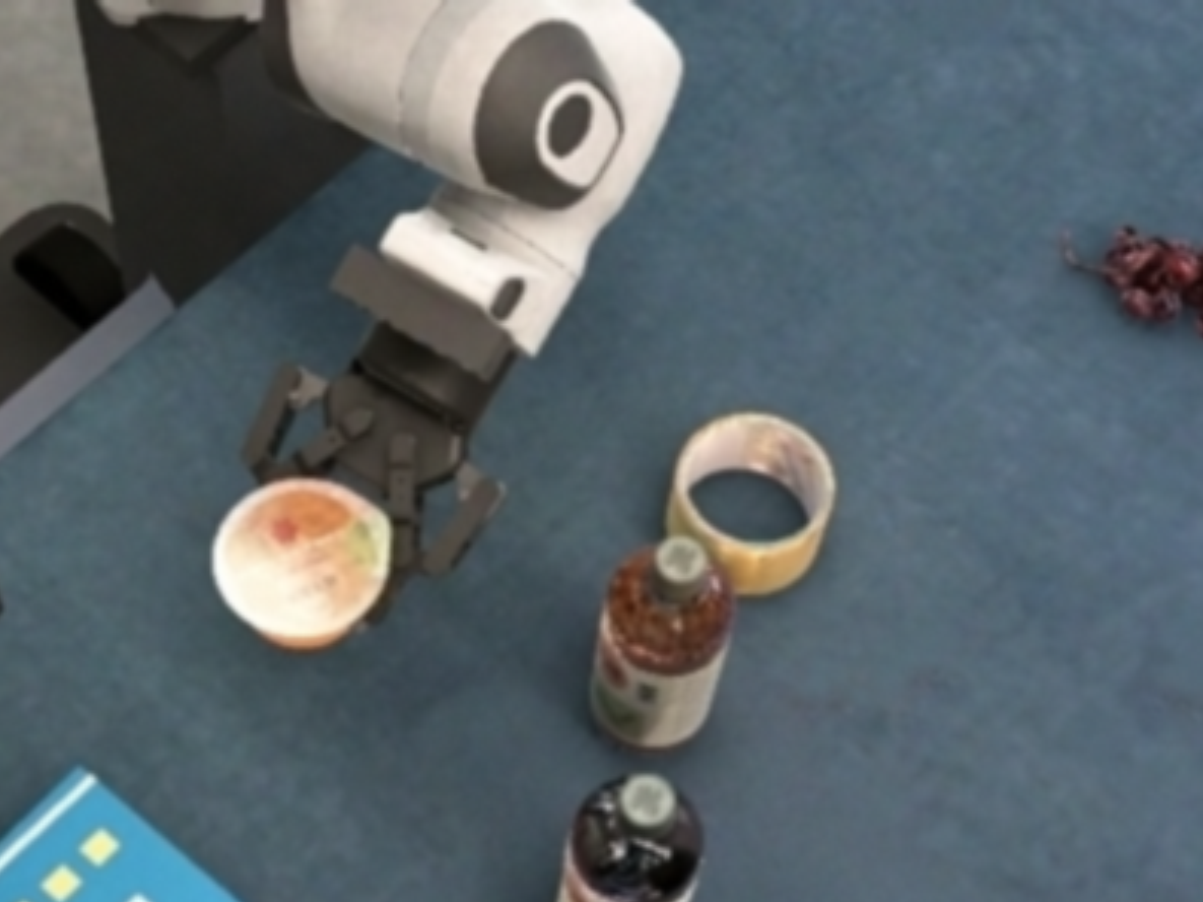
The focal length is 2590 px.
**Planning a pinch grasp: is the orange cup seen at (309,565) narrower than the 0.42 feet finger gap?
(1) Yes
(2) No**
1

**distance from the orange cup seen at (309,565) to the yellow tape roll seen at (805,470)?
(1) 1 foot
(2) 7 feet
(3) 4 feet
(4) 2 feet**
1

**How far into the scene is the reddish brown bottle seen at (653,681), counting from the camera?
(1) 8 feet
(2) 2 feet
(3) 4 feet
(4) 16 feet**
3

